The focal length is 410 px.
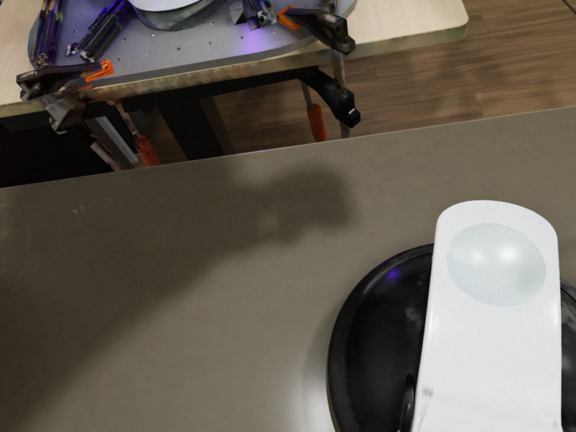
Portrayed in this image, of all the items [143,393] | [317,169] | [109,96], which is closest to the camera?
[143,393]

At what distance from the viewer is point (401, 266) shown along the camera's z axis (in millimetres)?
150

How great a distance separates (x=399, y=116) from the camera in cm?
145.5

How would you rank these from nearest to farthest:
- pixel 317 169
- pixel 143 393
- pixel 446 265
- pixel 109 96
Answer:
pixel 446 265, pixel 143 393, pixel 317 169, pixel 109 96

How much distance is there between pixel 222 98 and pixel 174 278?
1.586 m

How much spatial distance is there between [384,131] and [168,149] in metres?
0.809

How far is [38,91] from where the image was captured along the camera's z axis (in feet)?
1.625

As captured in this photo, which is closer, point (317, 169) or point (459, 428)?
point (459, 428)

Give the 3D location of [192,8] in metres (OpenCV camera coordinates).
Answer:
(-0.119, -0.258, 0.514)

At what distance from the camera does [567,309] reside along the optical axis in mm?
129

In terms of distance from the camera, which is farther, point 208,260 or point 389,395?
point 208,260

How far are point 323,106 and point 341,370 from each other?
1.495 m

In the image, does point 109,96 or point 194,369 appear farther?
point 109,96

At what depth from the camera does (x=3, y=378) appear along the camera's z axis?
0.183 metres

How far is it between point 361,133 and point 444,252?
54.11 inches

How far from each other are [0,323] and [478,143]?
0.815 ft

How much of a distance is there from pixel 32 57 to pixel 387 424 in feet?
1.931

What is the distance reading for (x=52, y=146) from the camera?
110.1 cm

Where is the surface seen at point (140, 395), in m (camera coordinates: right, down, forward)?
(-0.060, 0.073, 0.168)

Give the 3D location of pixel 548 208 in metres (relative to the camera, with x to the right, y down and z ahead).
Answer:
(0.112, -0.003, 0.178)

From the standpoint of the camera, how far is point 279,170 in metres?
0.217

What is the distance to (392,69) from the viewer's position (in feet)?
5.211

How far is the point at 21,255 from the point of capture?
0.219 meters
